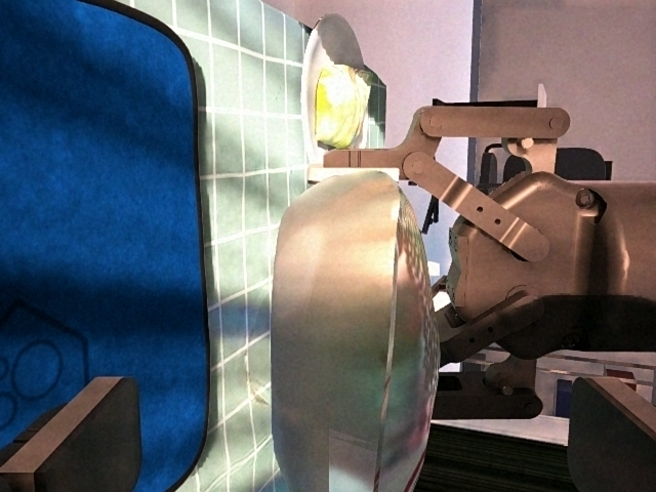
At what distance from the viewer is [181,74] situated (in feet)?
1.185

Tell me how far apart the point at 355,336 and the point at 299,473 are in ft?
0.115

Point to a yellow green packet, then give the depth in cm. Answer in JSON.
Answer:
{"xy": [337, 120], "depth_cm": 57.2}

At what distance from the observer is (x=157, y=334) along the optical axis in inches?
14.10

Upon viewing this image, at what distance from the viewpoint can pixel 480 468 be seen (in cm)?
122.2

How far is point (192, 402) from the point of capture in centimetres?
39.5

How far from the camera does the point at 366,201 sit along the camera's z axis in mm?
127

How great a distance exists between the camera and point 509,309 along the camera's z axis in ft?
0.788

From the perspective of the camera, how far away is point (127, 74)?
319mm

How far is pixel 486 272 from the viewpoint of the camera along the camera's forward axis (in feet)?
0.805

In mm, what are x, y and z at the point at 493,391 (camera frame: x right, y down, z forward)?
(75, 66, 262)

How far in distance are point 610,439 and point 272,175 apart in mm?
418

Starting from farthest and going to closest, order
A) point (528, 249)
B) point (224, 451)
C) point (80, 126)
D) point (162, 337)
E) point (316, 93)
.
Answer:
point (316, 93)
point (224, 451)
point (162, 337)
point (80, 126)
point (528, 249)

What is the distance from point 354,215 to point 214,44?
320mm

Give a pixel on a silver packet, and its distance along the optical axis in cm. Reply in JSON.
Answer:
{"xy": [341, 257], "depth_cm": 12.2}

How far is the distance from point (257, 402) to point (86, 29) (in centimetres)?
32.3

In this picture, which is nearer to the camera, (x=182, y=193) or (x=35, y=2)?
(x=35, y=2)

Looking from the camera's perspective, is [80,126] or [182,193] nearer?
[80,126]

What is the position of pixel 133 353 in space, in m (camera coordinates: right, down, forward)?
(-0.114, 0.063, 0.339)
